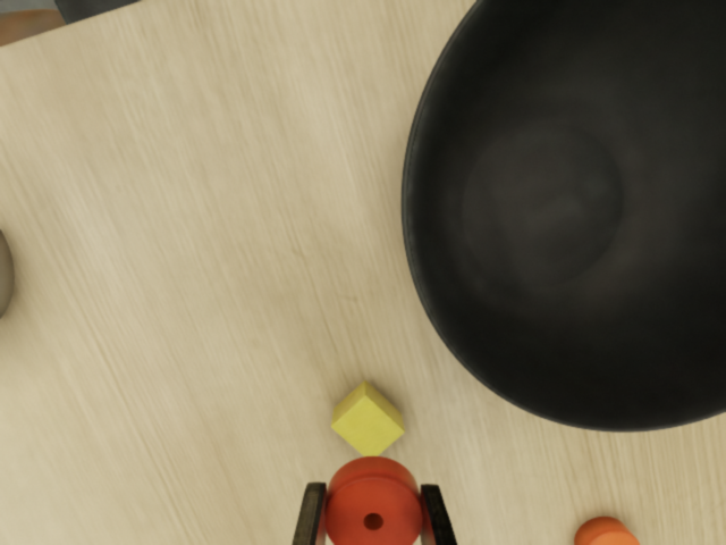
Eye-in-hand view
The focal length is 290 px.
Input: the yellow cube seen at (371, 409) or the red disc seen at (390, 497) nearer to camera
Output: The red disc
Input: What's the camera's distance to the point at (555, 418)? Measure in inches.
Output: 4.2 inches
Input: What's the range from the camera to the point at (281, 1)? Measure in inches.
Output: 5.6 inches
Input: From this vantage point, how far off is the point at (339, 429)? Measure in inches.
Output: 6.4 inches
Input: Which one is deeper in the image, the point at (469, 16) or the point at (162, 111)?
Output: The point at (162, 111)
